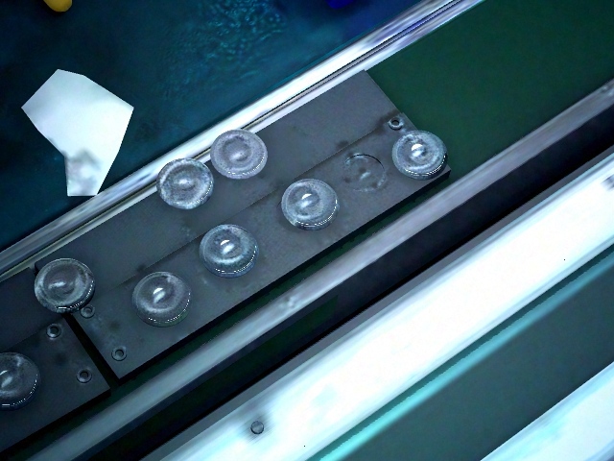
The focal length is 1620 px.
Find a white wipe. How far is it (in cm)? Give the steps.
Pixel: (87, 127)
Endpoints: (25, 103), (114, 159)
Apparent size = √((114 - 25)² + (159 - 103)²) = 105 px
True size ≈ 7.4 cm
Depth = focal length × true size / apparent size = 1620 × 7.4 / 105 = 114.2 cm
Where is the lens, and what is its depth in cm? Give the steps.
Pixel: (427, 147)
Endpoints: (392, 155), (448, 155)
Apparent size = 448 - 392 = 56 px
True size ≈ 3.8 cm
Depth = focal length × true size / apparent size = 1620 × 3.8 / 56 = 109.9 cm
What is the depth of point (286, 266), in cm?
105.4
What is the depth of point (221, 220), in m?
1.067
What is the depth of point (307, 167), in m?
1.093
